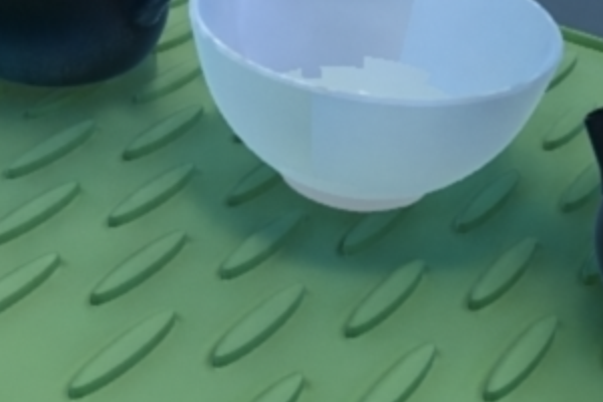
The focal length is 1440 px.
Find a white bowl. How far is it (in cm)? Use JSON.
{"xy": [431, 59], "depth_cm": 47.8}
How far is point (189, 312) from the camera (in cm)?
39.0
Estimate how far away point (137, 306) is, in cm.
39.1
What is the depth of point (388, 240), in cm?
42.8
